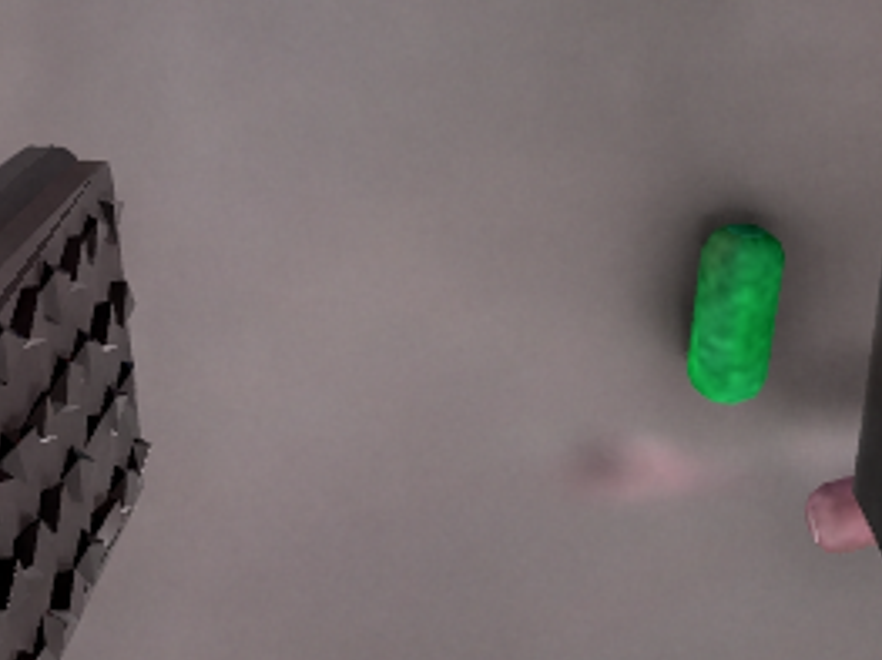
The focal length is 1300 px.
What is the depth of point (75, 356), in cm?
7.7
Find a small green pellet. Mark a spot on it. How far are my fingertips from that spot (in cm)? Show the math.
Where the fingertips would meet: at (502, 332), depth ~ 9.0 cm
Small green pellet: at (722, 316), depth ~ 14.6 cm
Forward = object depth - fingertip depth = 14.6 - 9.0 = 5.6 cm
Right of the fingertips ~ 2.5 cm
Down from the fingertips ~ -0.1 cm
Distance = sqrt(forward**2 + right**2 + down**2) = sqrt(5.6**2 + 2.5**2 + (-0.1)**2) = 6.1 cm
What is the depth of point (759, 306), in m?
0.15
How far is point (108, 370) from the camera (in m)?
0.09
